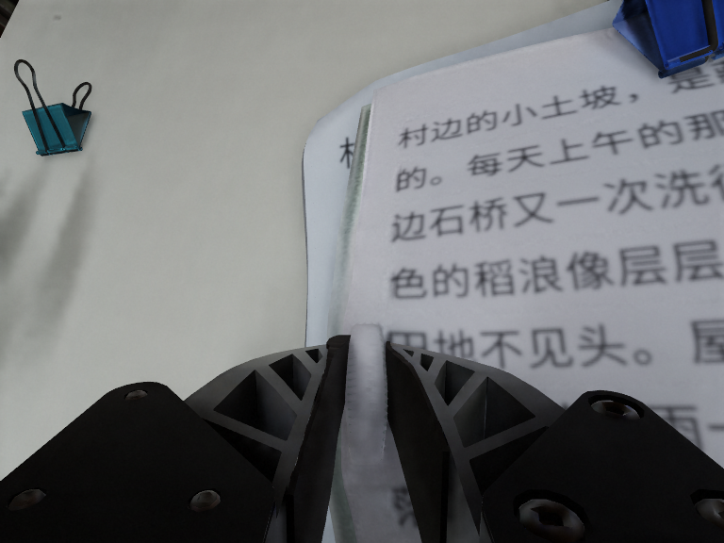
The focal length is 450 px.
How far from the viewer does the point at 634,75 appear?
0.473ft

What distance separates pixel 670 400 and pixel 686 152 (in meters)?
0.067

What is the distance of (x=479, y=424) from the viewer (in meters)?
0.077

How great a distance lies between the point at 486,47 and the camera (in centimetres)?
18.0

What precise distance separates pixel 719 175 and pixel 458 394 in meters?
0.100

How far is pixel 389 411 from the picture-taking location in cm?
10.4

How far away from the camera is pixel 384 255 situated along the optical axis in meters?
0.140

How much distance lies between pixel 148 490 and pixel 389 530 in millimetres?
96

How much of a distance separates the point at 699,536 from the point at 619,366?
8.6cm

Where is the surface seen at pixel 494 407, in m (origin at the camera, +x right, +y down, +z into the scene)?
(0.023, 0.023, 0.076)

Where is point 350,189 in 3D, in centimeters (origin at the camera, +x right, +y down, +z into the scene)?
(-0.4, -3.0, 16.4)

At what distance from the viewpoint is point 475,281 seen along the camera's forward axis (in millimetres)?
128

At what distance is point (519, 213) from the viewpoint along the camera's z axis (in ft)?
0.429

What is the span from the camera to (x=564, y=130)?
5.58 inches

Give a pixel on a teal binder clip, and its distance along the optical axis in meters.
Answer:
[66, 137], 0.290 meters

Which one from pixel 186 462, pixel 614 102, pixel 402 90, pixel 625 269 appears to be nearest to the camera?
pixel 186 462

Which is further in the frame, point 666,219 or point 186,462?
point 666,219

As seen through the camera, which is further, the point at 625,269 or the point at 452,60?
the point at 452,60
